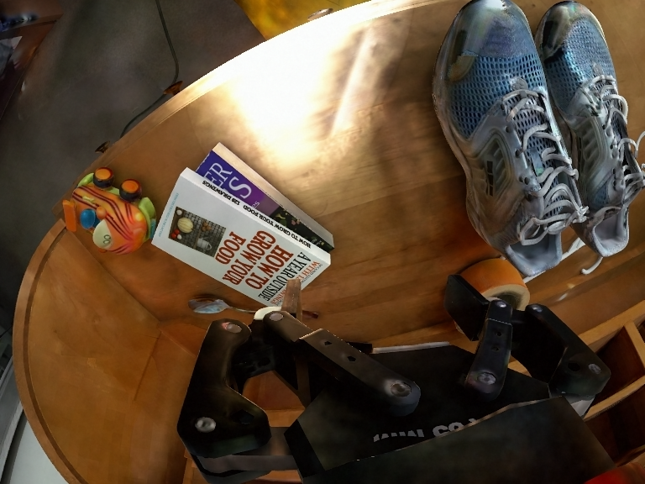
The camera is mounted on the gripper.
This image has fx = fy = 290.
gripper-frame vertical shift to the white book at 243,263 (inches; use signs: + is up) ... -1.6
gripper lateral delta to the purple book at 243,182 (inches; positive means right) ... -4.0
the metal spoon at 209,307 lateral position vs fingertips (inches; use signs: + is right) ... -8.1
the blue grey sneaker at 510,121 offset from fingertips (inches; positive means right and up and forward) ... [4.2, 4.2, 1.3]
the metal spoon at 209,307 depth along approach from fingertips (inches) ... 9.1
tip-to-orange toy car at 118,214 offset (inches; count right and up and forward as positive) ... [-10.0, 0.9, 4.4]
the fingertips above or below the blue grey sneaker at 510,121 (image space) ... below
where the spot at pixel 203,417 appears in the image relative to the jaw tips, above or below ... below
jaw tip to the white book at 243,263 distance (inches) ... 7.1
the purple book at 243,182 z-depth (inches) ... 10.4
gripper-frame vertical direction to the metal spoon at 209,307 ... down
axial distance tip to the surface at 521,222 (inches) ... 1.1
